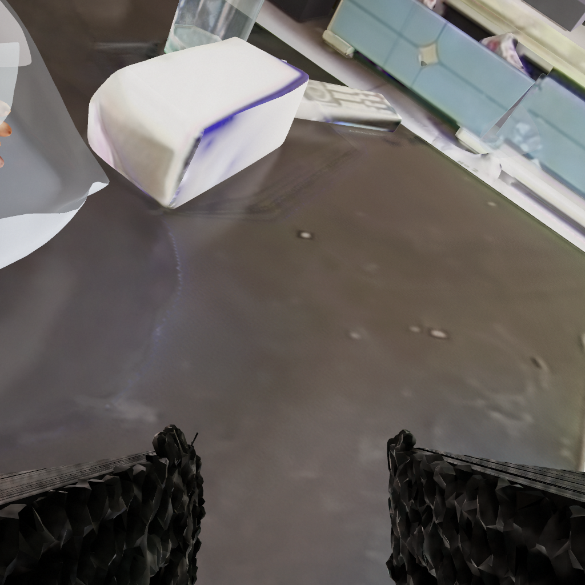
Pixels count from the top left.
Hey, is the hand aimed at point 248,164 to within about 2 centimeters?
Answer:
No
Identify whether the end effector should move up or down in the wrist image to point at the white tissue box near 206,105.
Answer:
Up
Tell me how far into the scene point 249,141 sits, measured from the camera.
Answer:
43.9 centimeters
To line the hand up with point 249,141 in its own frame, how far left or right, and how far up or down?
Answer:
Left 2.8 centimeters; up 5.9 centimeters
